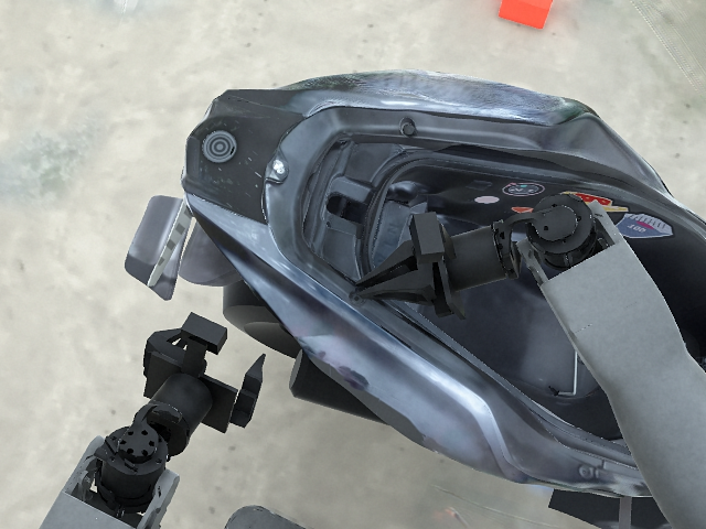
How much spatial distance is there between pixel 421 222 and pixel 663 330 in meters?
0.242

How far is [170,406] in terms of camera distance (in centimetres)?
88.7

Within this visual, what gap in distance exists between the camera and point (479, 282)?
2.944 ft

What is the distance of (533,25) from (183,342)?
1.438 metres

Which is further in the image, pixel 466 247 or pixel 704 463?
pixel 466 247

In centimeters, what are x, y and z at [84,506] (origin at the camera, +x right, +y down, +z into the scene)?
(-25.2, 22.7, 82.2)

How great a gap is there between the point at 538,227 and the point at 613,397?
0.578ft

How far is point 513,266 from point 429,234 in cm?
10.7

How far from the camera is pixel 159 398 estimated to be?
90.9cm

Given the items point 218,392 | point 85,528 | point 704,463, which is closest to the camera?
point 704,463

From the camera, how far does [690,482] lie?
2.491 feet

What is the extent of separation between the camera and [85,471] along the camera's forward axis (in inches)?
32.81

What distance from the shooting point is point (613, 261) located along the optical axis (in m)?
0.830

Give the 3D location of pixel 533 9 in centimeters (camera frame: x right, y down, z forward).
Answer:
(42.6, -60.3, 206.9)

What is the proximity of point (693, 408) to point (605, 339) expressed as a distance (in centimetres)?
9.6

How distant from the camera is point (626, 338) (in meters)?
0.804

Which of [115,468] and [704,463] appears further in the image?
[115,468]

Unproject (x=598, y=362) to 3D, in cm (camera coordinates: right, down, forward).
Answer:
(22.6, 9.0, 80.8)

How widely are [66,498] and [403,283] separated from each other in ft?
1.264

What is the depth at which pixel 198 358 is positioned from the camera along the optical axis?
906mm

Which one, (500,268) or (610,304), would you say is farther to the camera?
(500,268)

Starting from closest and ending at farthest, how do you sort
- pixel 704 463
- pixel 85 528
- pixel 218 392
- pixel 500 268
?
pixel 704 463, pixel 85 528, pixel 500 268, pixel 218 392

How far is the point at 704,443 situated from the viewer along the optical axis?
76.1 centimetres
